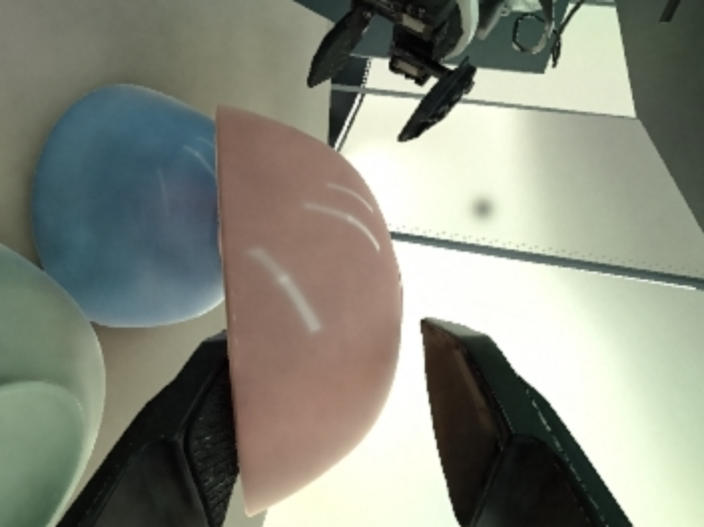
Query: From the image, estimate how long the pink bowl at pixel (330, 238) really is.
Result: That's around 8.9 cm.
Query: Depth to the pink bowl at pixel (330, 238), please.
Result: About 7.5 cm.
